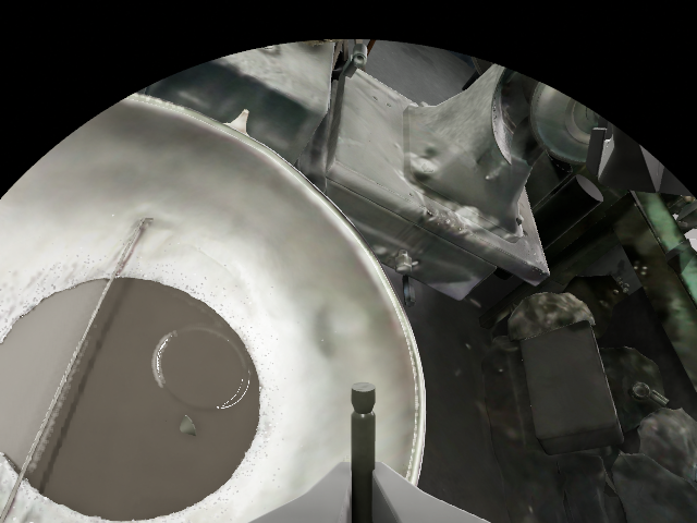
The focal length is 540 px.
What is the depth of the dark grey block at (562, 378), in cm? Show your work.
Actual span ≈ 36.7 cm
Edges: (549, 331), (583, 449)
Span in pixels = √((583 - 549)² + (449 - 331)²) = 123 px
Depth = focal length × actual span / span in pixels = 540 × 36.7 / 123 = 161.1 cm
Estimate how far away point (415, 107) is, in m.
0.73
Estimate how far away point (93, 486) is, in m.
0.28
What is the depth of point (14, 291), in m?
0.31
